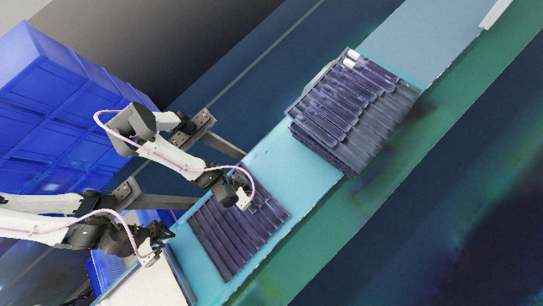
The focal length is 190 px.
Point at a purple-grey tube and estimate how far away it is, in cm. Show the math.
Pixel: (334, 129)
Edges: (305, 109), (343, 138)
Size in pixels = √((343 − 305)² + (138 − 109)²) = 48 px
Physical size ≈ 17.9 cm
Distance from the camera = focal length × physical size / size in pixels = 190 × 17.9 / 48 = 70.9 cm
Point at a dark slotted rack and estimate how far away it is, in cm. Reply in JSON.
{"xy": [366, 139], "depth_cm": 70.4}
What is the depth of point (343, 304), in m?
1.380
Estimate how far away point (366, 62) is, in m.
0.768
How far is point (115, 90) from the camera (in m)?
1.757
